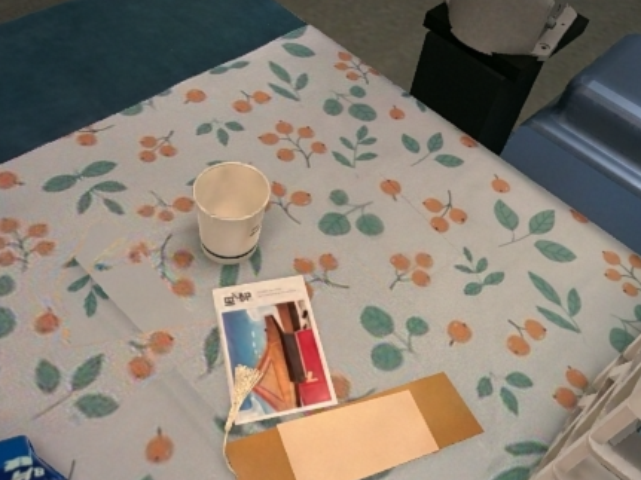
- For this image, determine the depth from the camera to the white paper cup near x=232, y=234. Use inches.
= 23.8
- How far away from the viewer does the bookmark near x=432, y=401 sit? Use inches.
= 22.9
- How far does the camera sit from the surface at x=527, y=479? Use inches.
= 21.6
